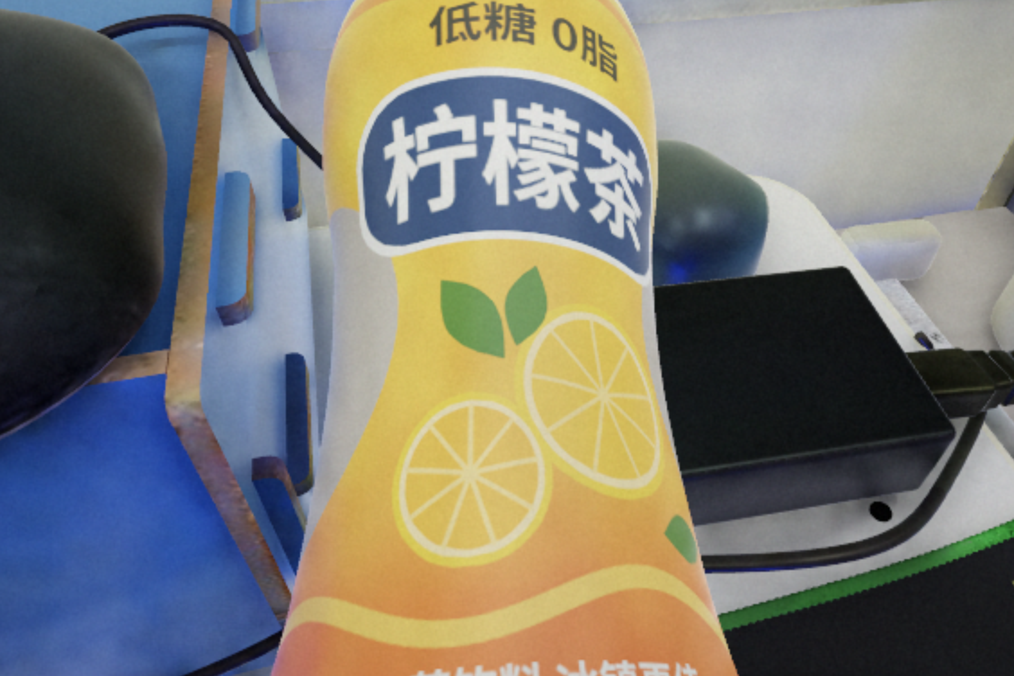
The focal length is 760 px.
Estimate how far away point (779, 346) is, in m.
0.243
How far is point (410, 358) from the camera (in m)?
0.102
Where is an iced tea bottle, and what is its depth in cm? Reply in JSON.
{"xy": [540, 396], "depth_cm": 9.8}
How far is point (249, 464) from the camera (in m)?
0.145
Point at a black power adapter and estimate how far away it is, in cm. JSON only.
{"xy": [745, 365], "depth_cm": 23.6}
